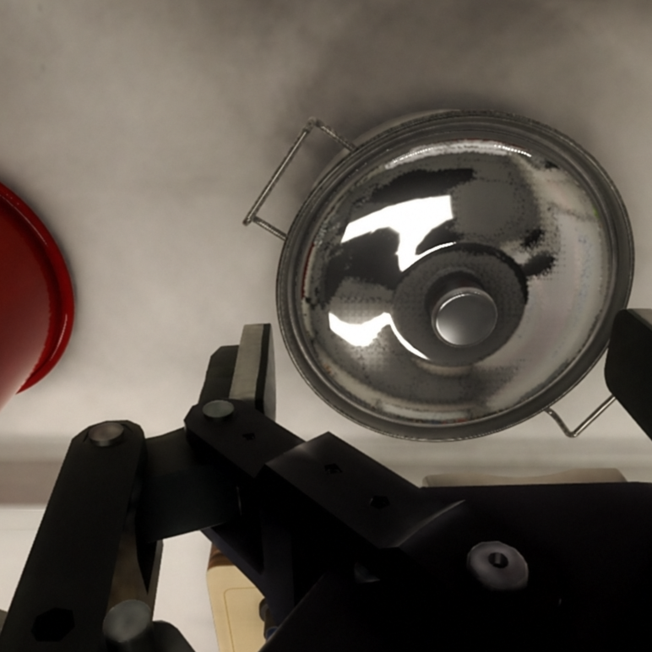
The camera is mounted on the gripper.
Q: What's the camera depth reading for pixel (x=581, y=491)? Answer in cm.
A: approx. 9.5 centimetres
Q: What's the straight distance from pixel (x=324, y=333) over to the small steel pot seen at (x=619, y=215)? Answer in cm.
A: approx. 8.4 centimetres
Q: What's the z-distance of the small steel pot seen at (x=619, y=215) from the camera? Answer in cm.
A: approx. 17.6 centimetres
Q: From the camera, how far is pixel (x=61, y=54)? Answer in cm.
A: approx. 18.9 centimetres
